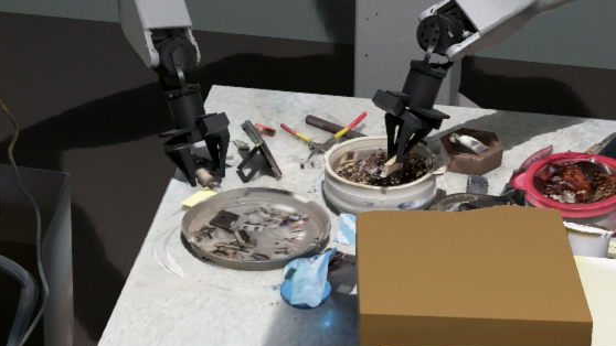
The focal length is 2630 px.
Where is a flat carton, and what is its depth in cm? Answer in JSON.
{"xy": [477, 270], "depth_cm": 386.7}
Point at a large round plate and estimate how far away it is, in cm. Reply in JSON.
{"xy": [310, 218], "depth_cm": 438.9}
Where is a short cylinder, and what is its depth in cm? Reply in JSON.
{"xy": [213, 177], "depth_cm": 446.2}
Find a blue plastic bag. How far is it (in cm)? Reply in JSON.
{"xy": [297, 294], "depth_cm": 412.7}
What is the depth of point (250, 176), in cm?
449.5
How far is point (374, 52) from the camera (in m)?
4.918
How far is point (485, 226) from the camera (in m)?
3.975
